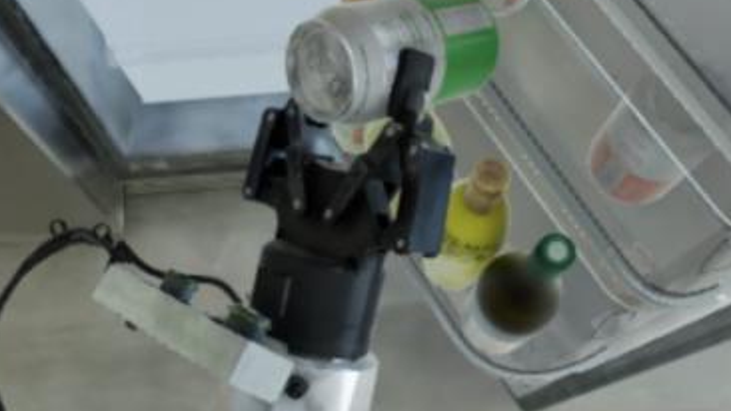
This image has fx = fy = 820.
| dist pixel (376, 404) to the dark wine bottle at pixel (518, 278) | 0.86 meters |
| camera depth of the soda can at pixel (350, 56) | 0.42 meters |
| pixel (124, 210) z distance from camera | 1.49 meters |
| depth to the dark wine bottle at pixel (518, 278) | 0.65 meters |
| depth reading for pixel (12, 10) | 0.98 meters |
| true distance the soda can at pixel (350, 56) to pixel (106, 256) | 1.21 meters |
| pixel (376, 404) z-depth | 1.45 meters |
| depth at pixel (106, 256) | 1.52 meters |
